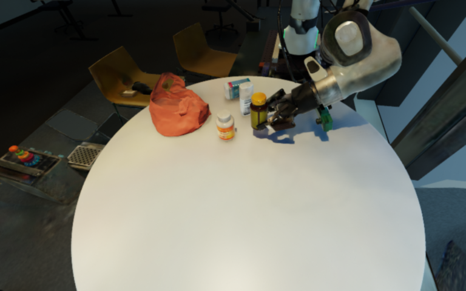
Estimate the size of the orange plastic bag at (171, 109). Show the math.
Real size ≈ 19.4 cm
Endpoints: (155, 127), (191, 89)
Size in pixels = √((191 − 155)² + (127 − 89)²) = 52 px
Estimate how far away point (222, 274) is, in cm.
41.9
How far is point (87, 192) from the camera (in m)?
0.562
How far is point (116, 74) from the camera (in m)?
1.407
